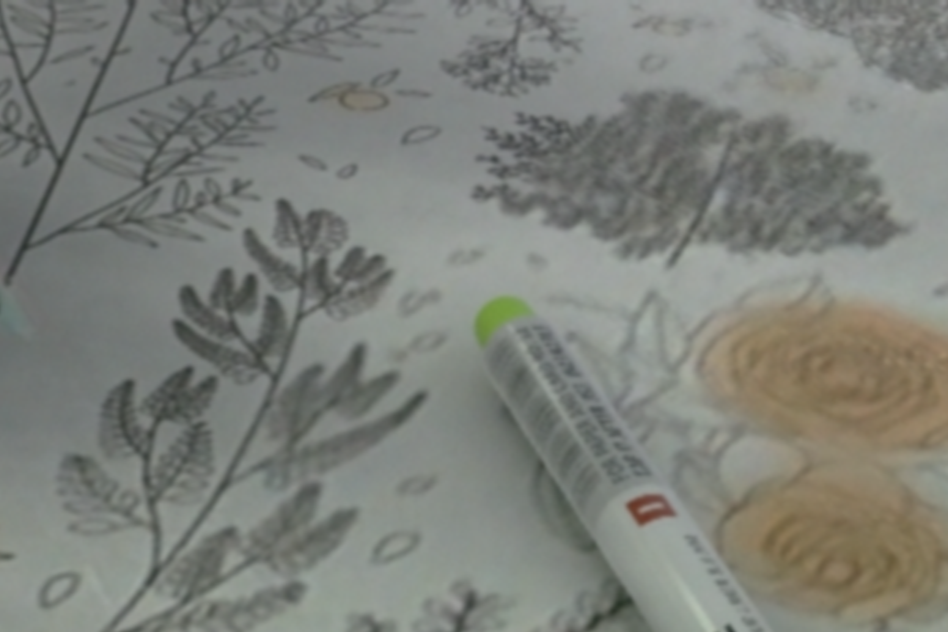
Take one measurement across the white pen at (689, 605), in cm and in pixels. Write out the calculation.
Real size ≈ 1.0 cm
Endpoints: (654, 631), (733, 575)
Size in pixels = √((733 − 654)² + (631 − 575)²) = 97 px
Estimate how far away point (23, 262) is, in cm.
32.2
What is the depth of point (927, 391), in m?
0.320
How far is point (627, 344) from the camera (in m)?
0.322
